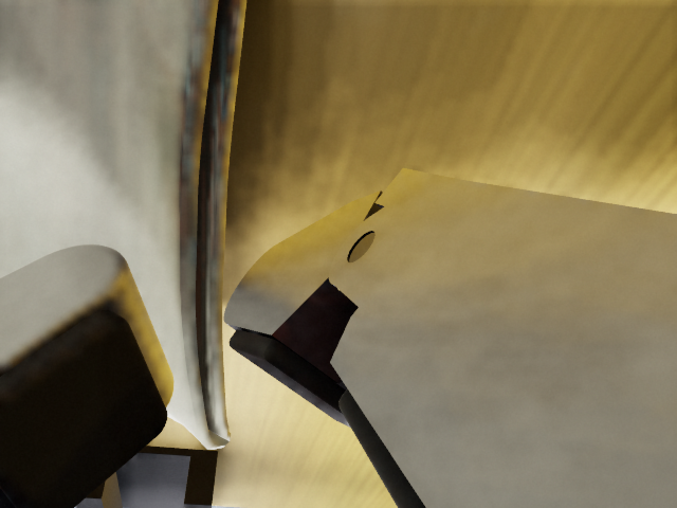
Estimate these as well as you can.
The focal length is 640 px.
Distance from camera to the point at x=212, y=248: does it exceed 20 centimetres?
No

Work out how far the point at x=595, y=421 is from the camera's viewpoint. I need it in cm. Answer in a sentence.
It's 2.9 centimetres away.

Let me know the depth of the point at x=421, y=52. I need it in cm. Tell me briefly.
11.0 centimetres or so.

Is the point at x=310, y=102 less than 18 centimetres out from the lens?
Yes

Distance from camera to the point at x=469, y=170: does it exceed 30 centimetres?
No

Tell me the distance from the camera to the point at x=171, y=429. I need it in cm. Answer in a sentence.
The camera is 23.9 centimetres from the point at x=171, y=429.

